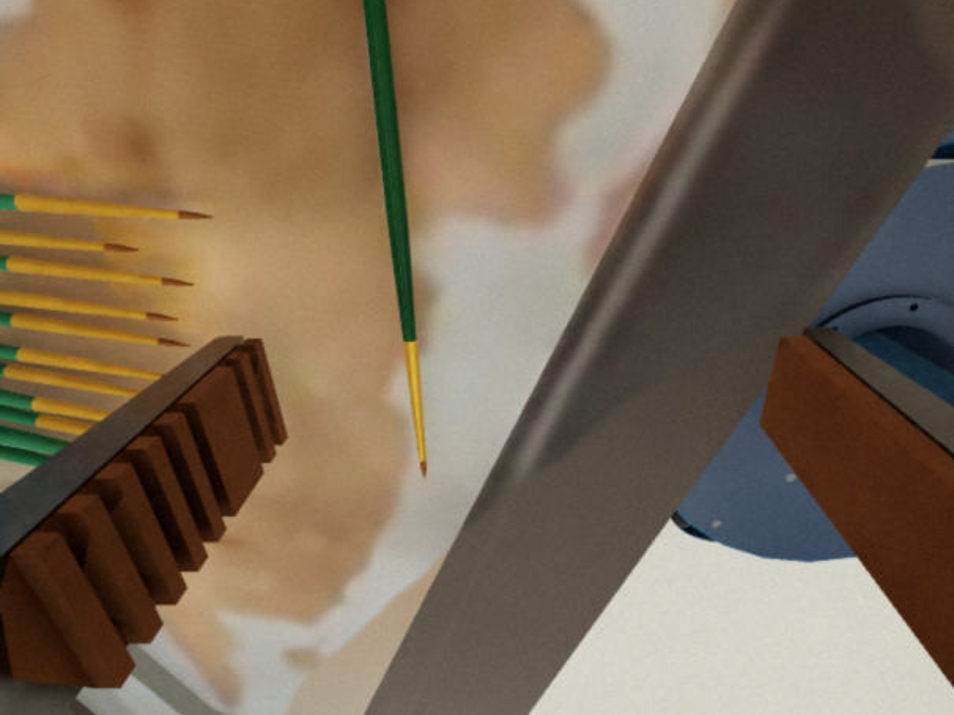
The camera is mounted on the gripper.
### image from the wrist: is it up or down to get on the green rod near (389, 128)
up

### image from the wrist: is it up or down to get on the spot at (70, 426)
down

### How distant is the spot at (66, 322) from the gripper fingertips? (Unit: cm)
10.8 cm

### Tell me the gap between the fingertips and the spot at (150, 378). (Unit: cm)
9.4 cm

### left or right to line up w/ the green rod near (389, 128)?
left

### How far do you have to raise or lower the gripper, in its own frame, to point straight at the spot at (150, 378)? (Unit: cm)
down by 2.1 cm

